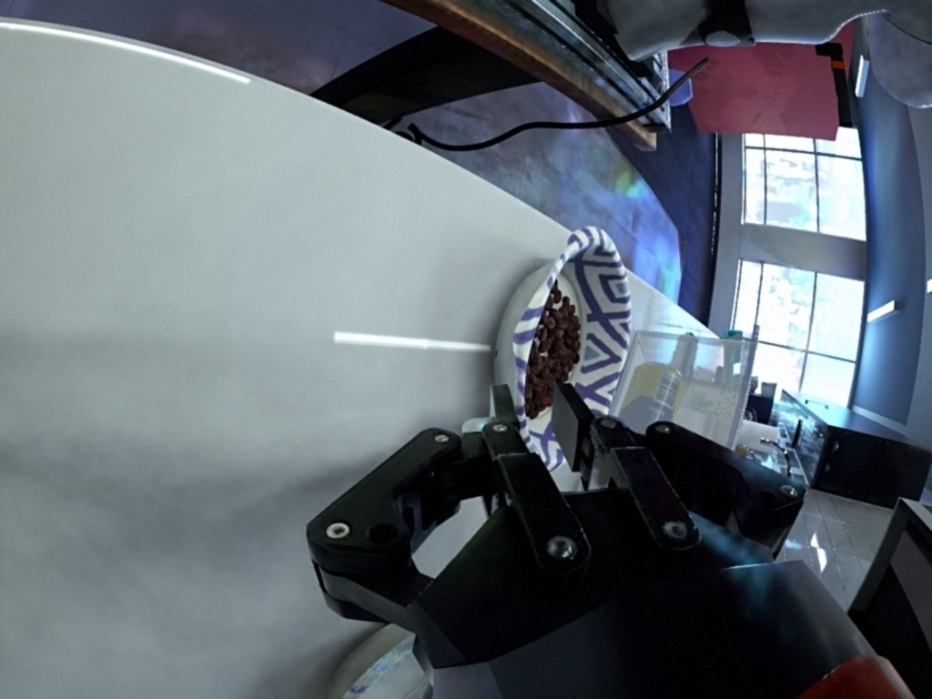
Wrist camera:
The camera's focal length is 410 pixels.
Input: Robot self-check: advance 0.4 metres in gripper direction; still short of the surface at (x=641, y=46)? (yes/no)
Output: no
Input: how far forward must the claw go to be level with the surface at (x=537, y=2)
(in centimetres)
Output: 15.1 centimetres
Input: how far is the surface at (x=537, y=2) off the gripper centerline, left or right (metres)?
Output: 0.036 metres right
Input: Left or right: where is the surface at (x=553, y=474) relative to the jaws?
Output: right
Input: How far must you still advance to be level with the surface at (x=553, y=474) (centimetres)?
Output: 11.2 centimetres
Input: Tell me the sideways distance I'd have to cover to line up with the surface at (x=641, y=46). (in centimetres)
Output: 16.4 centimetres right
